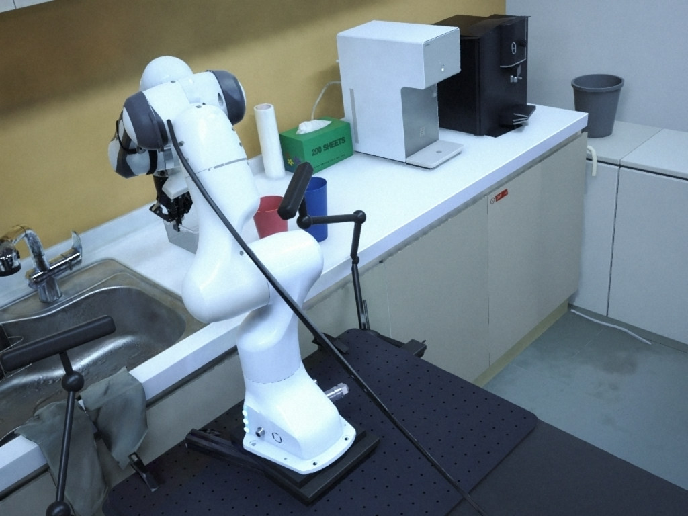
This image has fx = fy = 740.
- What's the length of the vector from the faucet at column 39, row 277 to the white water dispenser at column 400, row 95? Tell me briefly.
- Best guess: 112 centimetres.
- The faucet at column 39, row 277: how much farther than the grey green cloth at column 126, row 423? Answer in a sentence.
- The faucet at column 39, row 277 is 31 centimetres farther back.
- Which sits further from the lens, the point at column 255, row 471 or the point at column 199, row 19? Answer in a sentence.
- The point at column 199, row 19 sits farther back.
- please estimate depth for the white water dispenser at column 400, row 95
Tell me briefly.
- Roughly 220 centimetres from the viewpoint.
